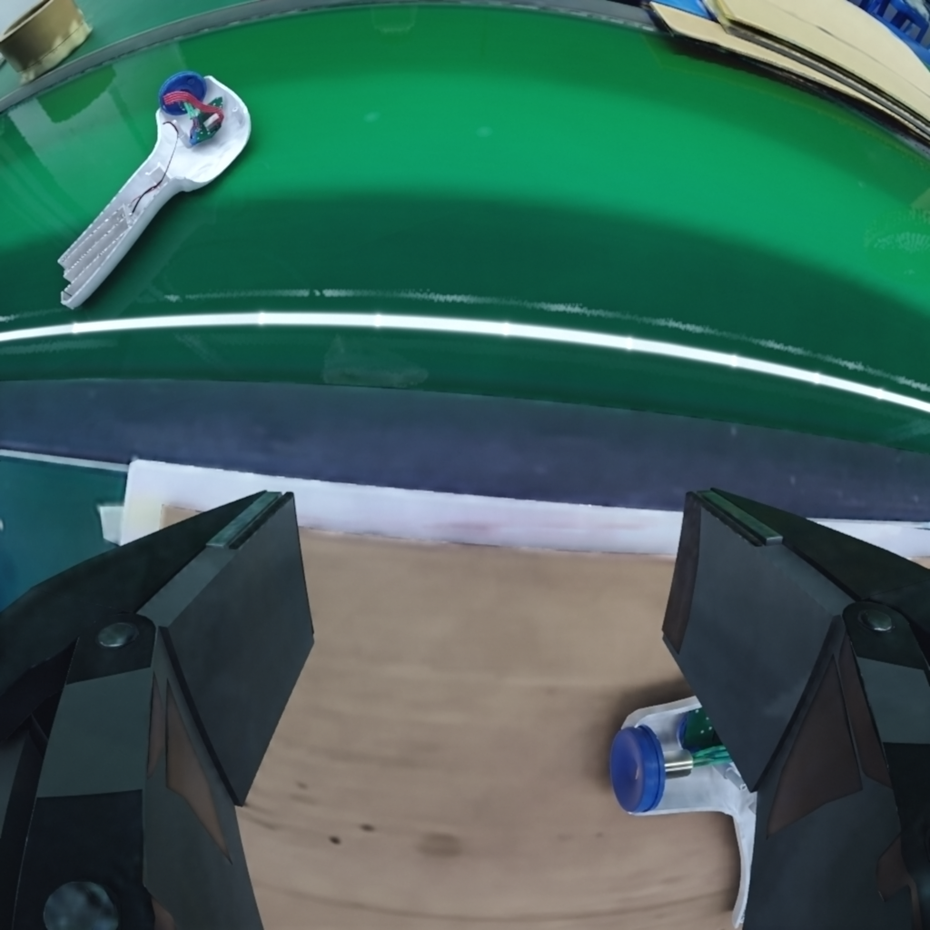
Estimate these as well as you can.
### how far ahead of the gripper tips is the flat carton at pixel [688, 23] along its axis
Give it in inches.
8.8 inches from the fingertips.

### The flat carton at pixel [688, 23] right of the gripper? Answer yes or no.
Yes.

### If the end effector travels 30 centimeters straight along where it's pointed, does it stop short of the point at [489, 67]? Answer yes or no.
No.

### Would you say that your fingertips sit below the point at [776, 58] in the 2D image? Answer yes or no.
Yes.

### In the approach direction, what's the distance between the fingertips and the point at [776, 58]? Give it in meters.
Looks like 0.219 meters.

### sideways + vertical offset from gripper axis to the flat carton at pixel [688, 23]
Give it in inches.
Move 6.3 inches to the right and 11.6 inches up.

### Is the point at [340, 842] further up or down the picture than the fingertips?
In the picture, the point at [340, 842] appears further down.

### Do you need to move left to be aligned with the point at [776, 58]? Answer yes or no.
No.

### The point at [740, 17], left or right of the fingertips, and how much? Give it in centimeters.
It's 20.8 centimeters to the right.

